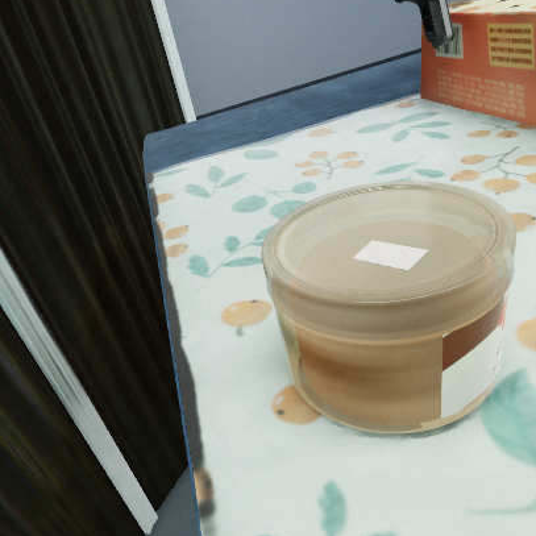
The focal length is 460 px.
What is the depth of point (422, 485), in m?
0.153
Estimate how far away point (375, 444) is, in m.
0.168
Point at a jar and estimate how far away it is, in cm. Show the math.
Position in the image: (449, 365)
Endpoints: (289, 372), (500, 359)
Size in pixels = sqrt((500 - 289)^2 + (372 - 359)^2) = 211 px
Actual size ≈ 7.4 cm
Depth = focal length * actual size / size in pixels = 460 * 7.4 / 211 = 16.1 cm
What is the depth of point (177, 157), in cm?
53.2
